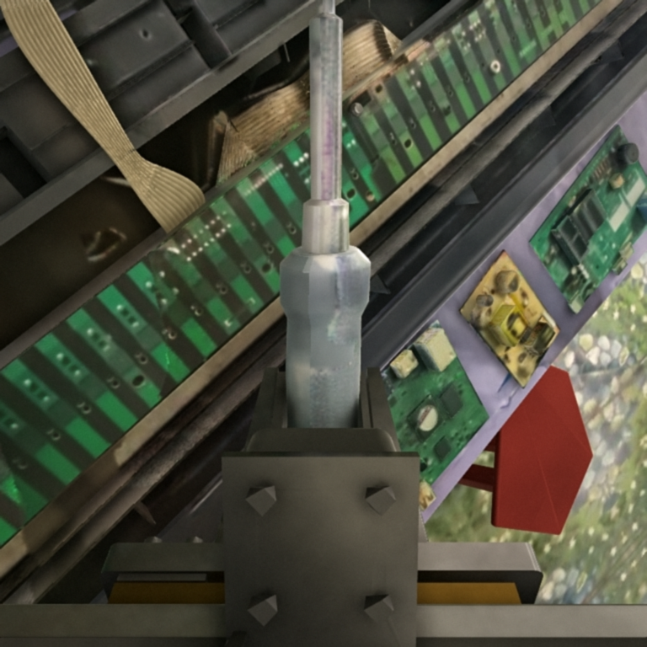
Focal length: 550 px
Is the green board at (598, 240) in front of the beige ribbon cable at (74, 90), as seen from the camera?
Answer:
no
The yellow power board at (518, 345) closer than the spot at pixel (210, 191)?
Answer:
no
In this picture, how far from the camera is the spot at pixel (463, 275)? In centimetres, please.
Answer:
33 centimetres
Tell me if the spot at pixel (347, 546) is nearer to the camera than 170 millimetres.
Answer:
yes
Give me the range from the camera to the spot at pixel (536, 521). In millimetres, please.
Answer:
941 millimetres
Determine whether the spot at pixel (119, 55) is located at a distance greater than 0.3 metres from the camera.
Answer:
no
